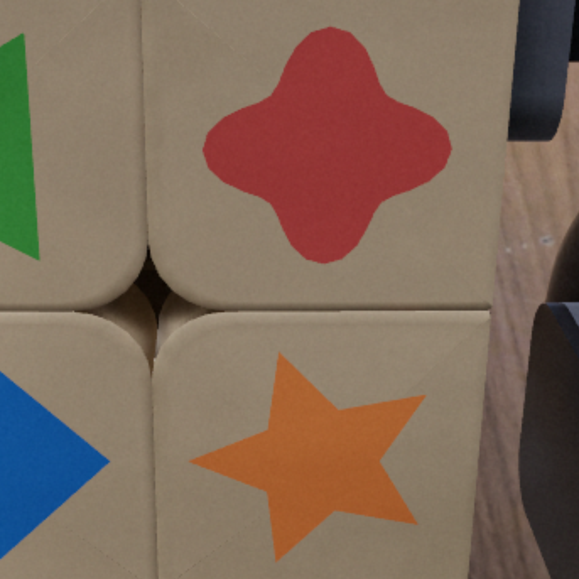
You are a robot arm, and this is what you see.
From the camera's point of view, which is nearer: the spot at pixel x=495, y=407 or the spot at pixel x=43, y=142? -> spot at pixel x=43, y=142
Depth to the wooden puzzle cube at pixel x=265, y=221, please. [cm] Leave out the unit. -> 8.8
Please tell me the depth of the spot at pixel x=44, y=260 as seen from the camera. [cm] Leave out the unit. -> 8.9
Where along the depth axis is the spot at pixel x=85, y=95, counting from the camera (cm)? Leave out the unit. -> 8.4
